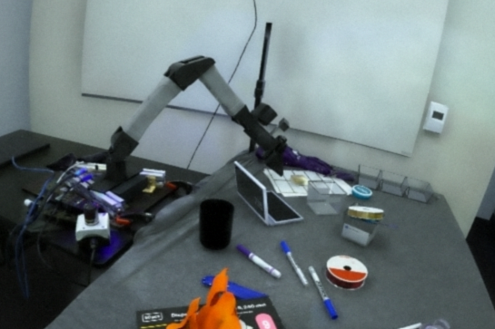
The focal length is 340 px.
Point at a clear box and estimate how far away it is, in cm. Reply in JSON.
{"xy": [321, 198], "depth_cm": 100.4}
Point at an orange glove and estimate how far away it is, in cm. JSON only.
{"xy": [219, 324], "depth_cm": 48.2}
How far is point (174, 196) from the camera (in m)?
1.00
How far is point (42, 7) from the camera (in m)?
1.50
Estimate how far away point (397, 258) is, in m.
0.89
